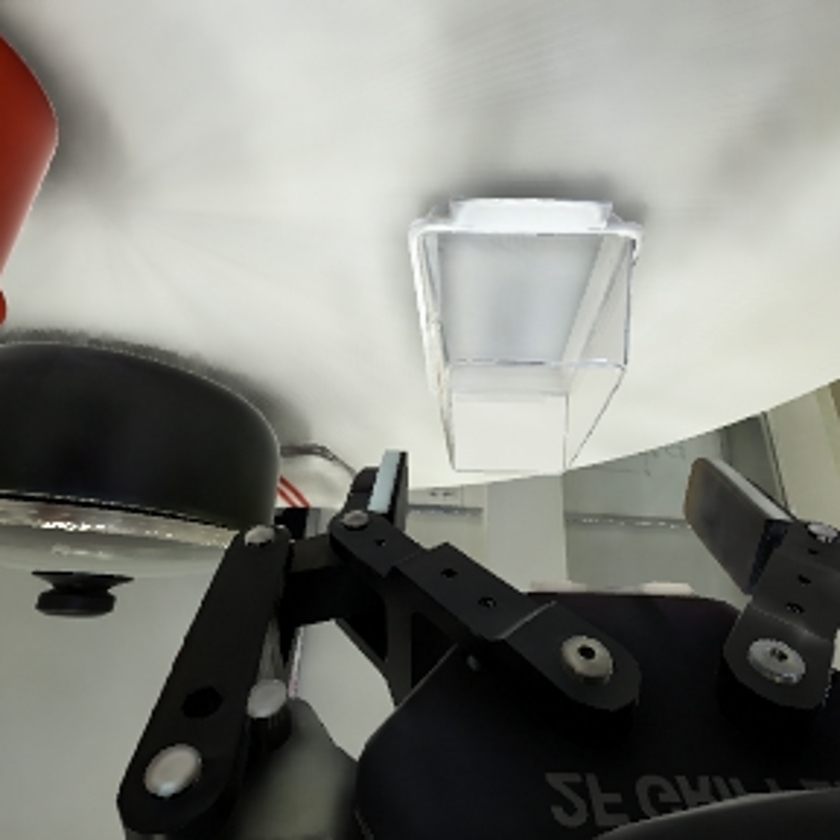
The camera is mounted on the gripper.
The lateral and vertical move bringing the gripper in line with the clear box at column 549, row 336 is 1.0 centimeters right and 3.1 centimeters up.
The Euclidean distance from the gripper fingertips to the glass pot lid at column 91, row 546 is 28.0 centimeters.
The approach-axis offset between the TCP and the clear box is 4.8 centimeters.
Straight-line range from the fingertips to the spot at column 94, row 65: 20.2 centimeters.
